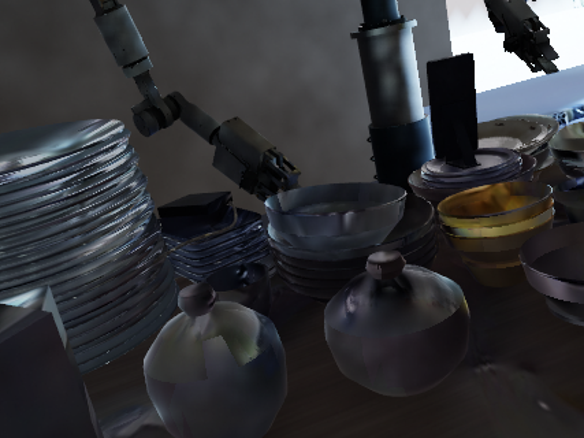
Input: What's the distance from my viewpoint to the yellow bowls at [483, 236]? Answer in a sentence.
Output: The distance between the lens and the yellow bowls at [483, 236] is 714 millimeters.
Input: Depth reading at the tureen at [421, 342]? Answer in a sentence.
Output: The z-distance from the camera to the tureen at [421, 342] is 547 millimeters.
Input: does the smartphone at [443, 85] exceed 2000 millimeters in distance from the camera
Reply YES or NO.
Output: NO
Input: Is the spot at [376, 56] nearer the camera than the spot at [25, 398], or is it the reverse? Answer in a sentence.
Output: Of the spot at [376, 56] and the spot at [25, 398], the camera is closer to the spot at [25, 398].
Input: How do the spot at [49, 301] and the spot at [125, 54] compare, which is closer to the camera? Answer in a sentence.
Output: From the camera's viewpoint, the closer of the spot at [49, 301] and the spot at [125, 54] is the spot at [49, 301].
Input: what is distance of the spot at [382, 47] to the camera
Answer in a sentence.
Output: The range from the camera to the spot at [382, 47] is 1474 millimeters.
